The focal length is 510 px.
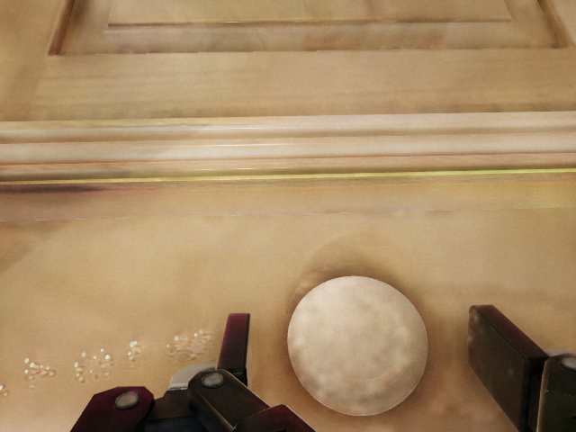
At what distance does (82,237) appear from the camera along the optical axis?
0.657 feet

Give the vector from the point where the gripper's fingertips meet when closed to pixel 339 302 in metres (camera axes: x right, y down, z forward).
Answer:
(-0.006, -0.009, -0.007)

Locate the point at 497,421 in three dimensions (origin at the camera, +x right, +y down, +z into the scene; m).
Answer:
(0.068, 0.067, 0.166)

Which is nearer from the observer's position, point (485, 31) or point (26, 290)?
point (26, 290)

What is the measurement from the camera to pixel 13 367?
0.17 meters

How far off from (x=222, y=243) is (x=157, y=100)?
0.299ft

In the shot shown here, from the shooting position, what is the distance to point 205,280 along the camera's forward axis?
19.1 cm

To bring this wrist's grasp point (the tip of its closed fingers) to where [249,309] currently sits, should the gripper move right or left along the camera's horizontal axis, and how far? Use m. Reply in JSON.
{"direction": "left", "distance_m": 0.037}

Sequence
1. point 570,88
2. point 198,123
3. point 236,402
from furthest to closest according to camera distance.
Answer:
1. point 570,88
2. point 198,123
3. point 236,402

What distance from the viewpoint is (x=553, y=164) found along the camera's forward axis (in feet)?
0.75

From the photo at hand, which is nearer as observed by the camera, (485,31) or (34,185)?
(34,185)

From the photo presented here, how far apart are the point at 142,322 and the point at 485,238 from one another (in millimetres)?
135

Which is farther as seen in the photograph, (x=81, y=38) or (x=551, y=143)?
(x=81, y=38)

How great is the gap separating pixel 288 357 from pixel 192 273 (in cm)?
4.8

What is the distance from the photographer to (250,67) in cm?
26.2

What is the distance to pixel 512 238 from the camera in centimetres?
20.2

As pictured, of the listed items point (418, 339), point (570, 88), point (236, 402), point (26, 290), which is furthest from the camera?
point (570, 88)

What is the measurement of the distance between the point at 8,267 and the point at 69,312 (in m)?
0.03

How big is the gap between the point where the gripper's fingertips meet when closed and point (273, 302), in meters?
0.03

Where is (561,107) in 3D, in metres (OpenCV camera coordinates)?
(0.134, -0.053, 0.250)

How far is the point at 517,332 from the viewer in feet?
0.47

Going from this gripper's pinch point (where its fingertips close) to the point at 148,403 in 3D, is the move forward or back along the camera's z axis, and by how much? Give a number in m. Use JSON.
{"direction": "back", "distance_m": 0.062}

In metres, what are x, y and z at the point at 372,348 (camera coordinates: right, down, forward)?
(0.026, 0.041, 0.156)

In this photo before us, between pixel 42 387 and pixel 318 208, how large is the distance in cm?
12.0

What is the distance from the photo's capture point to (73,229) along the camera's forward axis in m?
0.20

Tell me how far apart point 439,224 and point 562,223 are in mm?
50

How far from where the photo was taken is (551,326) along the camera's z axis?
184 millimetres
